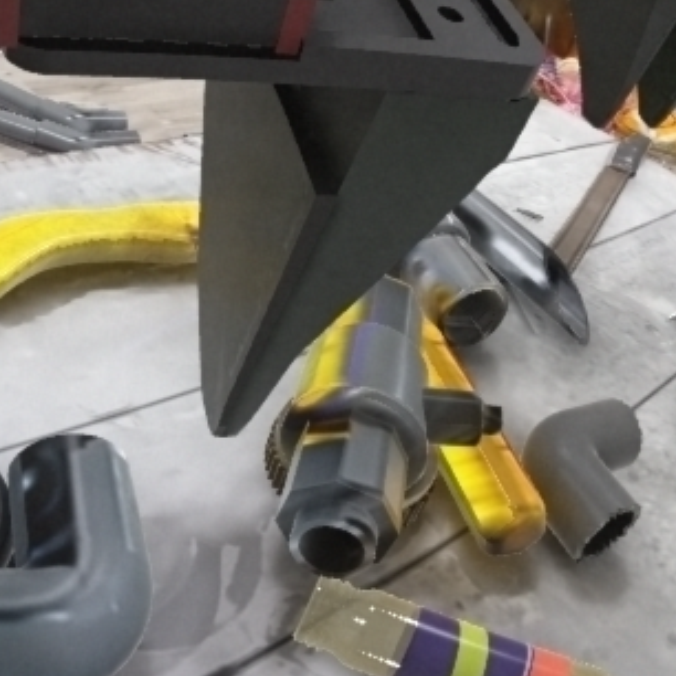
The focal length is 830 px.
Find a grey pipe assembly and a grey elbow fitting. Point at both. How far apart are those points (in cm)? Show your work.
Grey pipe assembly: pixel (370, 442), depth ≈ 20.5 cm
Grey elbow fitting: pixel (74, 522), depth ≈ 18.6 cm
Difference in the image plane ≈ 7.4 cm
Depth difference = 20.5 − 18.6 = 1.9 cm
Straight-line distance = √(difference in the image plane² + depth difference²) = √(7.4² + 1.9²) = 7.6 cm
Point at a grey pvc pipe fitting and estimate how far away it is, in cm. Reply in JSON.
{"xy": [557, 465], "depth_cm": 25.1}
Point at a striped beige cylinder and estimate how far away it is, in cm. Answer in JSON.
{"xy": [394, 639], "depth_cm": 18.9}
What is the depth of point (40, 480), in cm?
19.7
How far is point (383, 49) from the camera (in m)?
0.083
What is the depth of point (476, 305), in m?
0.343
